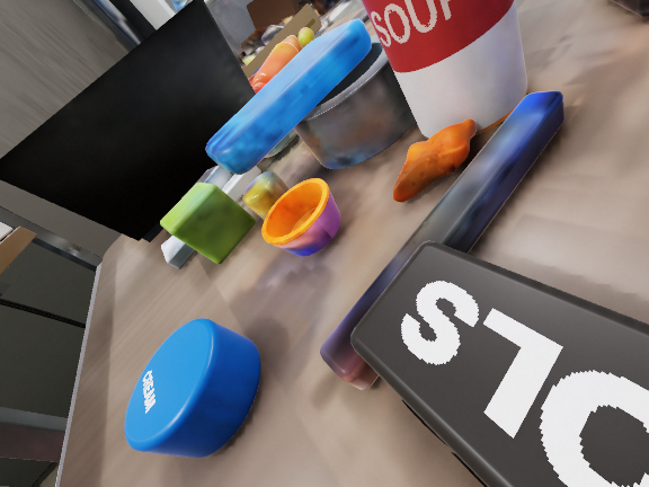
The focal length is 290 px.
For the blue tin located at x=218, y=384 and the orange cup located at x=303, y=196, whose distance to the camera is larger?
=> The orange cup
What's the camera depth reading for the spot at x=209, y=283? In centimetres, please.
=> About 25.7 centimeters
Along the viewing direction, how far away is the green cube located at x=215, y=226? In centimetres, please.
=> About 25.2 centimeters
